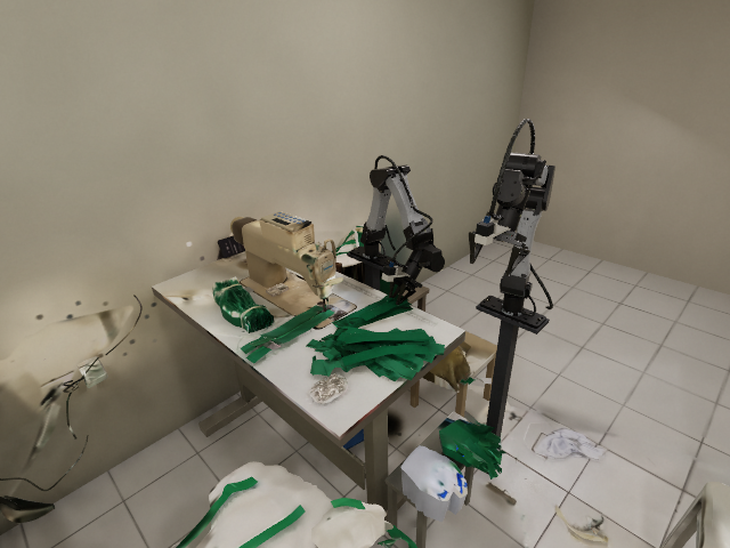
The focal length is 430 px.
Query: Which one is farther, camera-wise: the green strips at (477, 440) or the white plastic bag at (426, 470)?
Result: the green strips
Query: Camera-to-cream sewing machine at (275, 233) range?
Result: 1.41 m
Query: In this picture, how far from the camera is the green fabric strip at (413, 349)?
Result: 1.21 m
